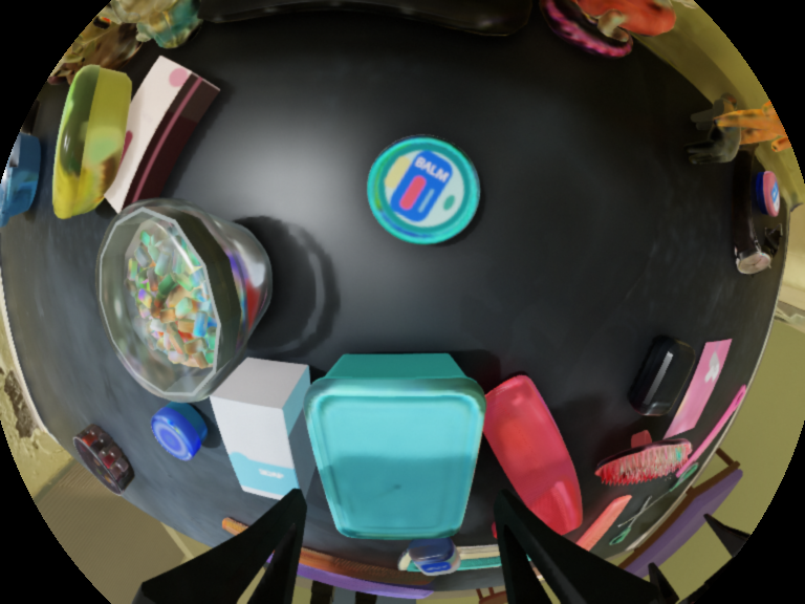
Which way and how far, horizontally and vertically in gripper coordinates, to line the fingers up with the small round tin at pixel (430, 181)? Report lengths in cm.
1.2 cm to the right, then 12.0 cm up.
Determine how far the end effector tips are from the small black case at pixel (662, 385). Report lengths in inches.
6.7 in.
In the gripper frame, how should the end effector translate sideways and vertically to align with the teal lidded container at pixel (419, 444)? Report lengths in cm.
0.8 cm to the right, then 2.2 cm up.
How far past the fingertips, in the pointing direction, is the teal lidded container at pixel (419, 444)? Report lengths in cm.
1.4 cm.
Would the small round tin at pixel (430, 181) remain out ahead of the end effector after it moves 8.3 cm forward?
No.
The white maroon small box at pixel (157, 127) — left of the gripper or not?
Yes.
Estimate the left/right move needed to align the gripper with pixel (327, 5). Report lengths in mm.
35 mm to the left.
